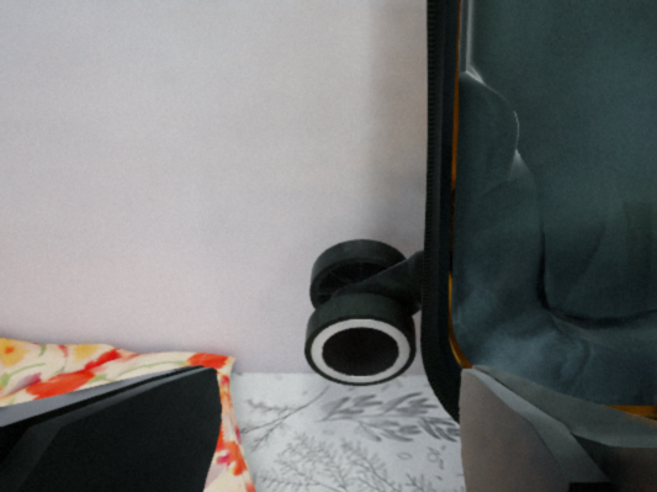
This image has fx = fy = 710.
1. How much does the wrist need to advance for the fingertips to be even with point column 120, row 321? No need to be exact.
23 cm
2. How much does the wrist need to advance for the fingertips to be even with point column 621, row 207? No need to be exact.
17 cm
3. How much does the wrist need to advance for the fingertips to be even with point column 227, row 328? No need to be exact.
23 cm
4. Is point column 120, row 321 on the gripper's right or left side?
Left
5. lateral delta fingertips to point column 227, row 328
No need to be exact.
Left: 9 cm
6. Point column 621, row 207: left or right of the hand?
Right
